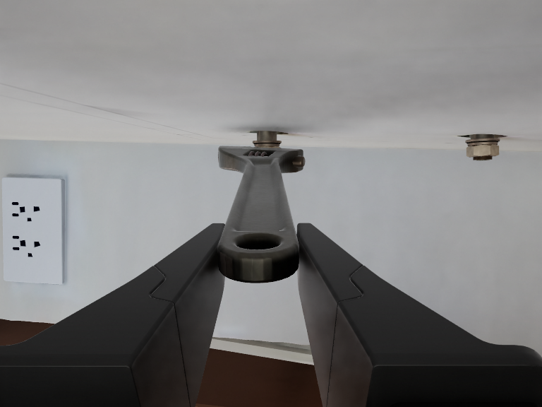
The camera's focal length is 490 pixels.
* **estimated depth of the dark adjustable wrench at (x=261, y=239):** 0.131 m
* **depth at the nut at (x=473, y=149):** 0.290 m
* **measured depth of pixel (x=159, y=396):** 0.087 m
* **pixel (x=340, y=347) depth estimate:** 0.092 m
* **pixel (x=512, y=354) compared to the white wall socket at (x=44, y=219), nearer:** pixel (x=512, y=354)
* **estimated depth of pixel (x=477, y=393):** 0.076 m
